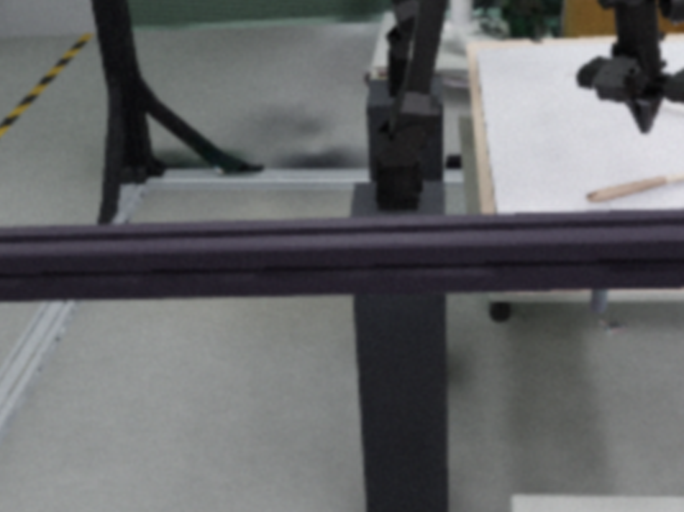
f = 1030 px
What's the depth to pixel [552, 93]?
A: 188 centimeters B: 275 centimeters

A: 188 centimeters

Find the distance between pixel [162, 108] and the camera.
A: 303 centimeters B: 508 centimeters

A: 303 centimeters

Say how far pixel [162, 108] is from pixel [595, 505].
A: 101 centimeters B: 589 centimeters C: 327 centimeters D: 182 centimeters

D: 182 centimeters

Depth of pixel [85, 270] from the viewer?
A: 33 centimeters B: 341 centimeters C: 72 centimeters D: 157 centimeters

C: 72 centimeters

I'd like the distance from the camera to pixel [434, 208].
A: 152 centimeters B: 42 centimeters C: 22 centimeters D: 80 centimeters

A: 152 centimeters

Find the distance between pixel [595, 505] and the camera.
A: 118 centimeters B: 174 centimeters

B: 174 centimeters

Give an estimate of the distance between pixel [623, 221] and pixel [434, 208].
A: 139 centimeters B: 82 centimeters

B: 82 centimeters

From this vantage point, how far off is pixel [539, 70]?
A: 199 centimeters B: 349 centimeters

A: 199 centimeters

